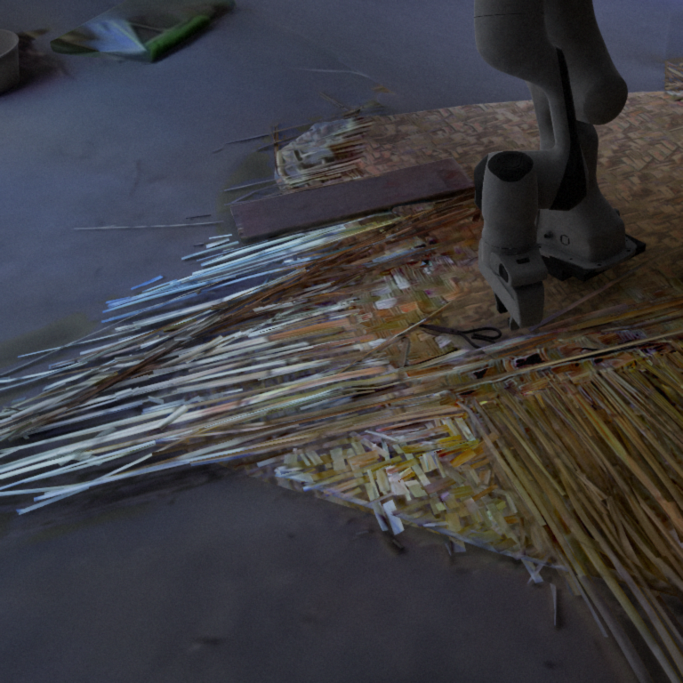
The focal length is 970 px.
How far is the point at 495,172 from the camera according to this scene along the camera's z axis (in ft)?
4.878

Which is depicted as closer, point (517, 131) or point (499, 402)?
point (499, 402)

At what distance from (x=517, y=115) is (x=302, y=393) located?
124.8cm

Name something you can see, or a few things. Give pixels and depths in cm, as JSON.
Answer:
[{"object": "yellow reeds", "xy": [592, 366], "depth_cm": 175.7}, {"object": "wooden board", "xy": [293, 207], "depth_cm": 229.5}, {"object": "loose brown reed", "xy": [178, 348], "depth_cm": 189.7}]

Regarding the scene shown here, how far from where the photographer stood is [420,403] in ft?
5.660

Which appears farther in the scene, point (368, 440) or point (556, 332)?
point (556, 332)

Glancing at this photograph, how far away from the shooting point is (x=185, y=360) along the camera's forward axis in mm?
1875

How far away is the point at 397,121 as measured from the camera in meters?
2.675

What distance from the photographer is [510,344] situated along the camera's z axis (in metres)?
1.806

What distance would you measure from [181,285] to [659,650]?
49.29 inches

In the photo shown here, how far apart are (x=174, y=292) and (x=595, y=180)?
89.1 cm

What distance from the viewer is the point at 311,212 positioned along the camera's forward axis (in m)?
2.263

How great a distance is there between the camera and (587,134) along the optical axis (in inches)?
73.34

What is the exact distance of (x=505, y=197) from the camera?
148.8 centimetres

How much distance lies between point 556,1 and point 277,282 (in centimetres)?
77.9

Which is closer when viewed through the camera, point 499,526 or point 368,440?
point 499,526

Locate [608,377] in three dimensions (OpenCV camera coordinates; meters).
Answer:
(0.475, 0.064, 1.729)

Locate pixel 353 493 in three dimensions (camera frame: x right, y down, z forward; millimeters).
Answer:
(19, 243, 1559)
